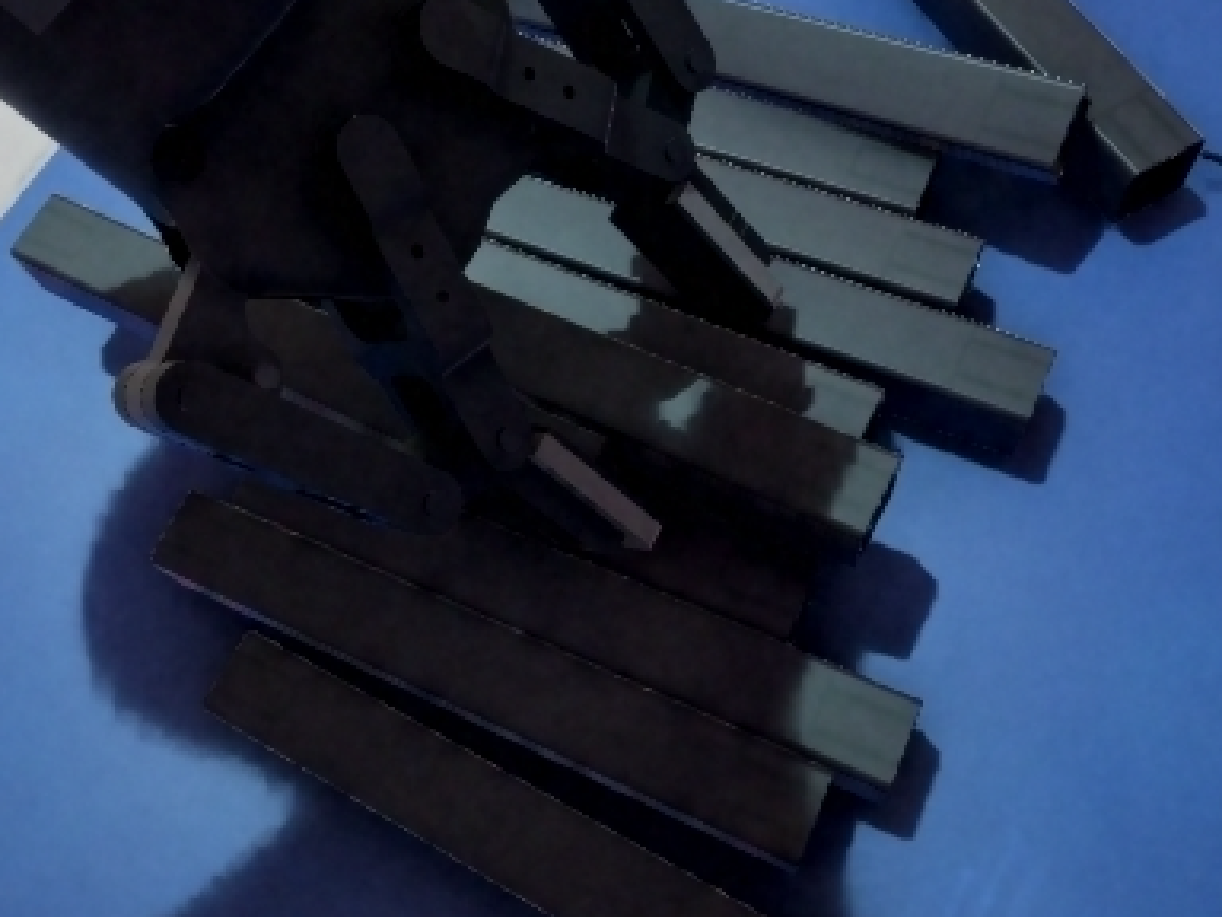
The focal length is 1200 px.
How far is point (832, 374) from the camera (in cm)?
28.4
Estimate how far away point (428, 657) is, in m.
0.274
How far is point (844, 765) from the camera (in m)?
0.250
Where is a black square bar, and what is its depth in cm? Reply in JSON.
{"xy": [332, 609], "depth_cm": 28.3}
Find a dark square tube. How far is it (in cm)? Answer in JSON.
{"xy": [650, 428], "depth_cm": 26.3}
